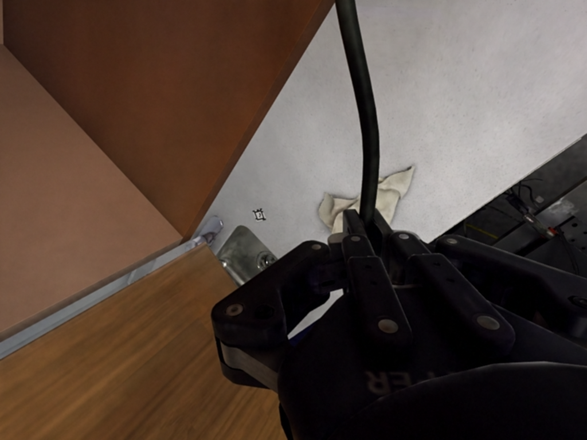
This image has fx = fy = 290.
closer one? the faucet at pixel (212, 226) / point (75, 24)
point (75, 24)
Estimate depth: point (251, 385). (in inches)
3.7 inches
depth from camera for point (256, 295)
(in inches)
3.8 inches
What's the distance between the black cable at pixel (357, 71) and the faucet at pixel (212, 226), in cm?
94.4 centimetres
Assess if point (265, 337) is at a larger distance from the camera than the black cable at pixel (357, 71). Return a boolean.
false
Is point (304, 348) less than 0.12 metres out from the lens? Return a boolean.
true
